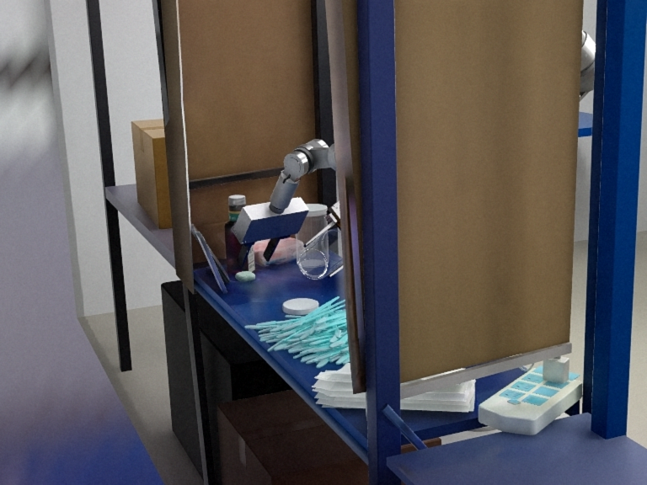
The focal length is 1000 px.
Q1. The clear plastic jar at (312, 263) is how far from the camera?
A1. about 2.31 m

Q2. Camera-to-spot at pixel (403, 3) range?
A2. about 1.45 m

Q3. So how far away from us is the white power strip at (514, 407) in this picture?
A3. about 1.64 m

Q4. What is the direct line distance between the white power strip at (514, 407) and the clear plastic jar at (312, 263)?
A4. about 0.78 m

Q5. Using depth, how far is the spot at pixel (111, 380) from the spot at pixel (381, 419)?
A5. about 2.44 m

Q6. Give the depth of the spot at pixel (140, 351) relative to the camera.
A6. about 4.09 m

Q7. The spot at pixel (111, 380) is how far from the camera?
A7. about 3.81 m

